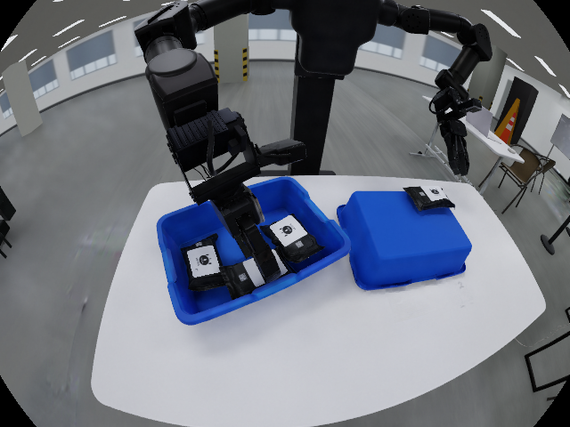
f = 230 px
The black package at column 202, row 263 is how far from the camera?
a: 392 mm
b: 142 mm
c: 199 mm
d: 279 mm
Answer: a
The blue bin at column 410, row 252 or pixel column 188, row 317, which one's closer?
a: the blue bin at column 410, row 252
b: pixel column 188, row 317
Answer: b
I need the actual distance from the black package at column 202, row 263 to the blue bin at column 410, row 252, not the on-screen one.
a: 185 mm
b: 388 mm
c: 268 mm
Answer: b
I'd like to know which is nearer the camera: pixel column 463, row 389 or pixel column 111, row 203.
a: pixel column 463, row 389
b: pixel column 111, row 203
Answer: a
